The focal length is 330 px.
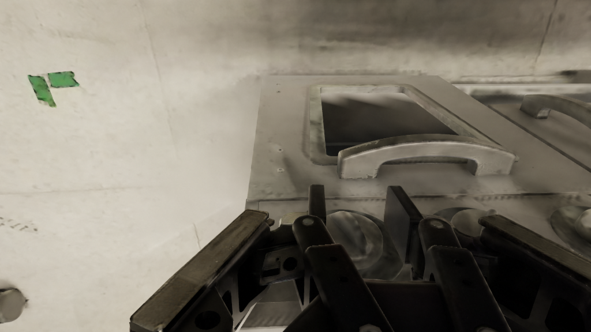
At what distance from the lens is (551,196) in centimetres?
22.1

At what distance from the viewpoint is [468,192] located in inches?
8.68

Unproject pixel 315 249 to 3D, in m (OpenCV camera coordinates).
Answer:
(0.006, 0.026, 0.100)

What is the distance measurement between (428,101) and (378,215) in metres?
0.224

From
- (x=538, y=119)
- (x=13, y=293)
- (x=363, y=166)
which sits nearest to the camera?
(x=363, y=166)

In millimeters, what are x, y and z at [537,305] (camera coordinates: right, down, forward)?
(77, 44, 105)

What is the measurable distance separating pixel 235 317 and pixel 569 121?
1.245 feet

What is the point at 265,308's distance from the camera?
0.455 ft

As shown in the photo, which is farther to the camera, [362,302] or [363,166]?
[363,166]

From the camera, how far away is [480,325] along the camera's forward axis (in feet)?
0.244

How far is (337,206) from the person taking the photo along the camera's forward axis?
209mm

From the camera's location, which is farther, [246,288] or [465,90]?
[465,90]

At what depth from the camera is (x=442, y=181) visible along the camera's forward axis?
0.231 meters

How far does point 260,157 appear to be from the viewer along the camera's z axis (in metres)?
0.259

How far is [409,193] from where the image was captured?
21.8 cm

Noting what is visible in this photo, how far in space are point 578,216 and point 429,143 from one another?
96 mm

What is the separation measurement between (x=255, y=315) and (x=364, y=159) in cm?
12.8
